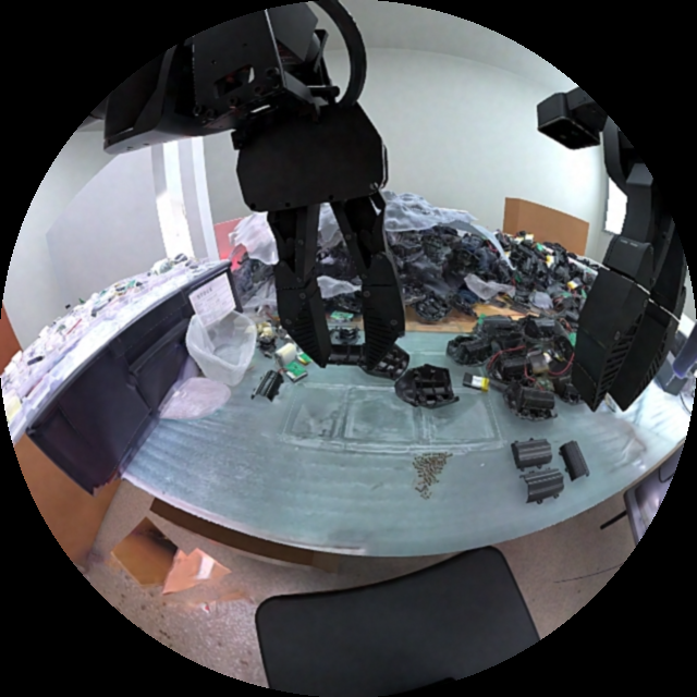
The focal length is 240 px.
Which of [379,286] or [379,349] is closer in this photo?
[379,286]

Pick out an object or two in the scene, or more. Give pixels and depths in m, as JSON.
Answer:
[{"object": "black cover", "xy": [356, 351], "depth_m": 0.216}, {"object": "translucent container", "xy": [229, 340], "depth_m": 0.290}, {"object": "dark grey crate", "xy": [96, 433], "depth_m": 0.115}]

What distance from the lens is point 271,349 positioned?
30.0 centimetres

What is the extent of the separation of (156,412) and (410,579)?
0.550 meters

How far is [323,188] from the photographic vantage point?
102mm

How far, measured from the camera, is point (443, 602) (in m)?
0.265

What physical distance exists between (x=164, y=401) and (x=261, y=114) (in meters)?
0.273

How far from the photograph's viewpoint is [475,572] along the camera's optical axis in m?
0.308

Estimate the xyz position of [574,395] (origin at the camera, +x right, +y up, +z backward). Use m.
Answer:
(0.258, -0.054, -0.185)

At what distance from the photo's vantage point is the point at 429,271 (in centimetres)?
35.9

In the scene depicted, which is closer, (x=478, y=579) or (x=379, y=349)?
(x=379, y=349)

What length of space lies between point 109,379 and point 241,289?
0.322 m

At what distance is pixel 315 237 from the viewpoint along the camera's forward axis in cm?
15.4

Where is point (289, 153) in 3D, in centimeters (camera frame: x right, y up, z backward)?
(-3.0, 9.9, -9.1)

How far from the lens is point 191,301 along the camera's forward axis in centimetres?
24.2

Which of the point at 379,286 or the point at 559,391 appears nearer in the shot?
the point at 379,286

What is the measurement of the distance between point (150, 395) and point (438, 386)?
0.299m

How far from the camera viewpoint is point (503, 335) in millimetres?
239
